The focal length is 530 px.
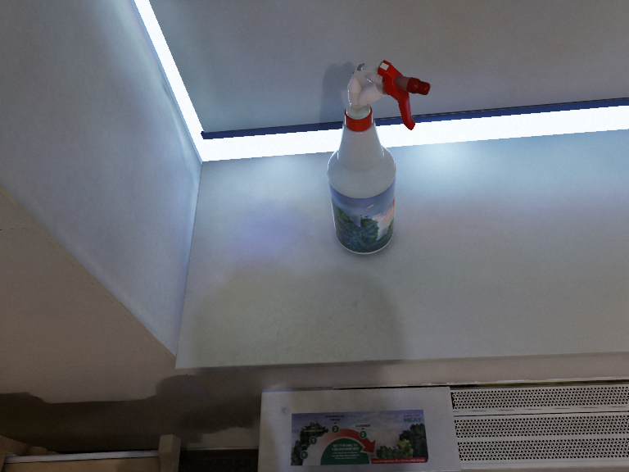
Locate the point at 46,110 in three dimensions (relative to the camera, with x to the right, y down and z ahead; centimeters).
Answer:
(-23.0, -10.8, 45.2)

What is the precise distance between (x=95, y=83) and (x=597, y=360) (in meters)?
0.731

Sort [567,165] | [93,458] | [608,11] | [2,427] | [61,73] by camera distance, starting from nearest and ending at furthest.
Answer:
1. [61,73]
2. [608,11]
3. [93,458]
4. [567,165]
5. [2,427]

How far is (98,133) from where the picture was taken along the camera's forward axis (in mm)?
541

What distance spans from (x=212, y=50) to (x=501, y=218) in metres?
0.478

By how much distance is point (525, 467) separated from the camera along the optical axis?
75.2cm

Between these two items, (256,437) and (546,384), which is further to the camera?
(256,437)

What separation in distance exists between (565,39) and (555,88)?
9.0 cm

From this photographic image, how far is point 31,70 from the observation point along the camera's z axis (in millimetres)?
434

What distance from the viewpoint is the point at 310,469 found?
780 mm

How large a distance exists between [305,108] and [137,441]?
873 millimetres

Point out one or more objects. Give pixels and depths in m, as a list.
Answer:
- spray bottle [362, 209]: 0.664 m

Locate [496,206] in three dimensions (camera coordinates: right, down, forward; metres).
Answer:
(0.272, -0.043, 0.786)

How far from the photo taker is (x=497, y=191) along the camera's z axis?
0.800 m

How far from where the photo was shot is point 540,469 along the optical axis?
2.476 feet

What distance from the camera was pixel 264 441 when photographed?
80.8 cm

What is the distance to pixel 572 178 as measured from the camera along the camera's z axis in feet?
2.617

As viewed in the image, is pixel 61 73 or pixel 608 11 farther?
pixel 608 11
